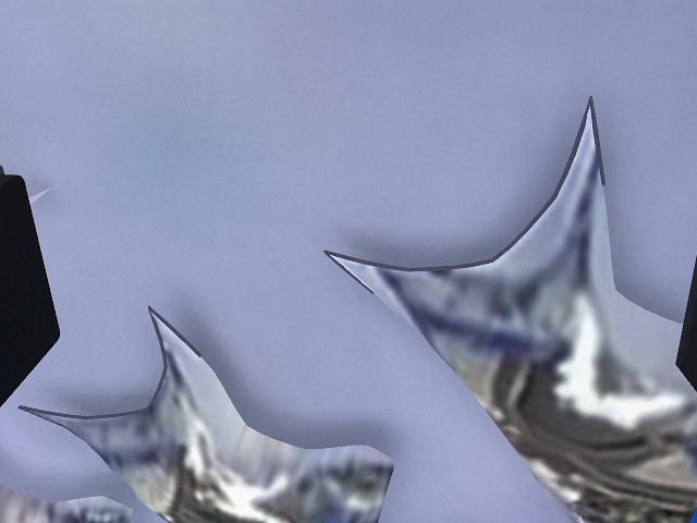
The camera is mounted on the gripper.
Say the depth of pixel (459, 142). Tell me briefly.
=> I'd say 12.7 cm.
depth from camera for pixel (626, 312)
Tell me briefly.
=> Maybe 12.5 cm.
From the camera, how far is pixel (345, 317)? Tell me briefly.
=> I'd say 15.2 cm.
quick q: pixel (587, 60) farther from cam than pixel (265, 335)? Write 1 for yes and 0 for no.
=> 0
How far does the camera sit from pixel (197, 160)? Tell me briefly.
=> The depth is 13.6 cm.
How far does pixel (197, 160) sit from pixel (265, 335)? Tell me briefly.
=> Roughly 4.9 cm.
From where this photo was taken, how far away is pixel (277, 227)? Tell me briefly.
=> Depth: 14.2 cm.
